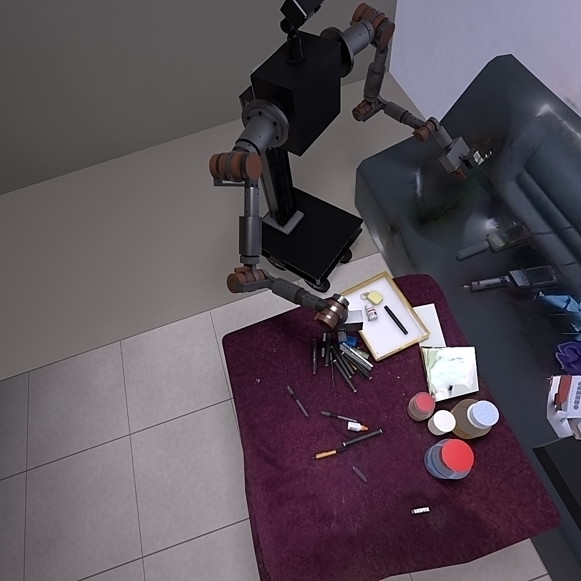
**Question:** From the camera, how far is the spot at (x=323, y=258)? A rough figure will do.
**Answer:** roughly 2.1 m

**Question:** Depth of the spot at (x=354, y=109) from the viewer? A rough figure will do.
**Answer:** roughly 1.8 m

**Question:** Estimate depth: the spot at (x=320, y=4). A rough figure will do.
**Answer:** roughly 1.1 m

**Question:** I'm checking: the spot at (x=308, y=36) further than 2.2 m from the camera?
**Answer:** no

